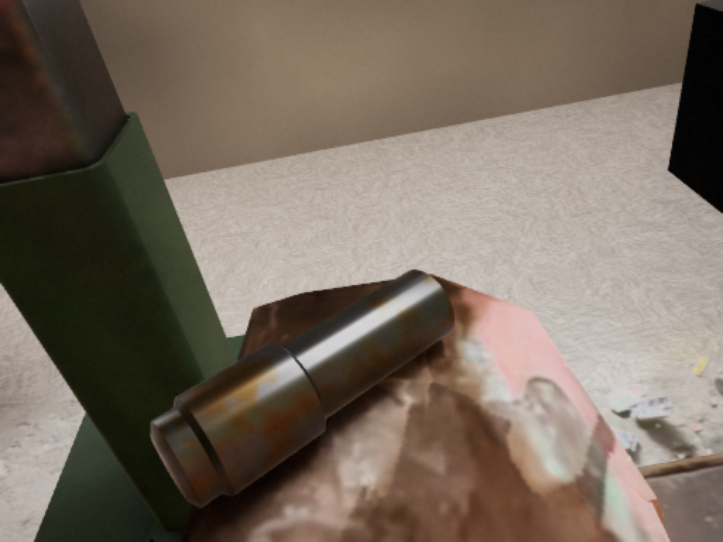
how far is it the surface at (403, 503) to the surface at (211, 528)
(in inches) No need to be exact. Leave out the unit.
2

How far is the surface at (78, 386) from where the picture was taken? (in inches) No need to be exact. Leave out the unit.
24

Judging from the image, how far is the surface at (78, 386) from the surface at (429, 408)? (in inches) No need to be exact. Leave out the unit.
22

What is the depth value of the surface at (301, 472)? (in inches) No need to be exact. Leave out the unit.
7

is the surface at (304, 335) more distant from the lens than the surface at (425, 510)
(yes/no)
yes

